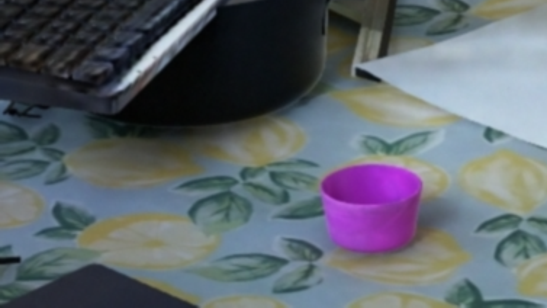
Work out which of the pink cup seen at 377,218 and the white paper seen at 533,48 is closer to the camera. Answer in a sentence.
Of the pink cup seen at 377,218 and the white paper seen at 533,48, the one in front from the camera's view is the pink cup.

